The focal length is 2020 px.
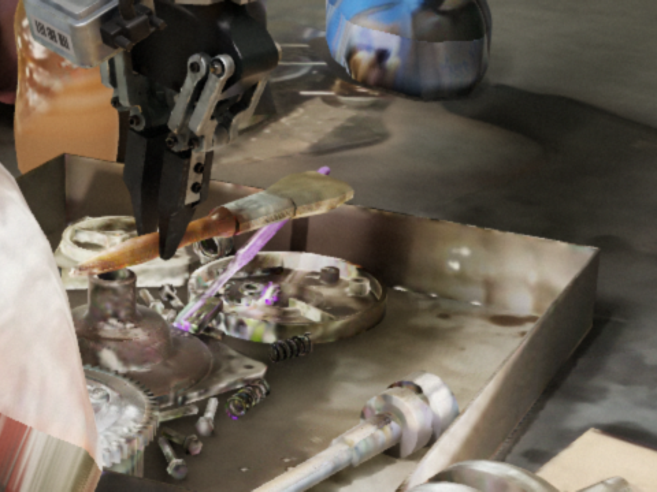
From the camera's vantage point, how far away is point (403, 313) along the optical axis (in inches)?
46.90

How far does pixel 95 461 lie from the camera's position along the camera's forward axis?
2.361 feet

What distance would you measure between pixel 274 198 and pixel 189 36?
142mm

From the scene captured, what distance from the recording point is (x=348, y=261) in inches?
48.44

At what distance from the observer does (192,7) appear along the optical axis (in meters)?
0.88

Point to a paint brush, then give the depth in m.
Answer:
(251,212), 0.991 m

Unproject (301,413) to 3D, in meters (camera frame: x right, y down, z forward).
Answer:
(-0.014, 0.088, 1.063)

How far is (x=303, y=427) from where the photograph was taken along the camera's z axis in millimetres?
1048

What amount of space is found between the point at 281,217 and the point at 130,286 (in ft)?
0.37

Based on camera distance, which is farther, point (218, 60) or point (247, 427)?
point (247, 427)

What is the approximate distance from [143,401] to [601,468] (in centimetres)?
23.2

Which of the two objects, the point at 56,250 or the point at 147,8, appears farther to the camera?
the point at 56,250

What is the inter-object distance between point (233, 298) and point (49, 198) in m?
0.16

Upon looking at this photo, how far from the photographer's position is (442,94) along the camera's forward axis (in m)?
1.59

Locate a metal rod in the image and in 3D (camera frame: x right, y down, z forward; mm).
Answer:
[398,421], at (35, 88, 1008)

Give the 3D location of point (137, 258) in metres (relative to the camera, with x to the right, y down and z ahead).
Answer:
(-0.089, 0.006, 0.941)

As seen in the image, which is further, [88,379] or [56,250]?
[56,250]

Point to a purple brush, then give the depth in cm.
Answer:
(199,306), 114.1 cm

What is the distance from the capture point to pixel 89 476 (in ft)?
2.36

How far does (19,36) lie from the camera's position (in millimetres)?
1324
